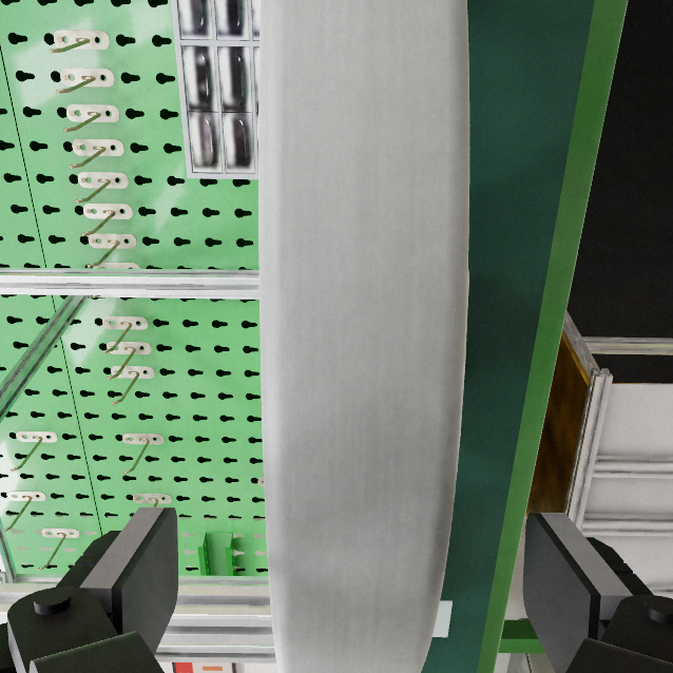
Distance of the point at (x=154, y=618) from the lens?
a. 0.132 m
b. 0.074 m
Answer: a.
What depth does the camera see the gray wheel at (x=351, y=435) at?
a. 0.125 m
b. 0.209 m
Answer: a.
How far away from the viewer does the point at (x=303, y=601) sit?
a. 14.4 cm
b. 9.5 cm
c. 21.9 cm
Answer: a.
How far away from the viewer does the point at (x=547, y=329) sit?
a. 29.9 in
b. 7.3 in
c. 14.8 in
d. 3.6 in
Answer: c.
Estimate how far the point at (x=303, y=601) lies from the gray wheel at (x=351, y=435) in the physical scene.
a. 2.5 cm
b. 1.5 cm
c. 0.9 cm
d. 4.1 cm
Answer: d.
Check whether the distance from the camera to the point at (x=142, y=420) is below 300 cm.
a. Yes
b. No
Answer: a.
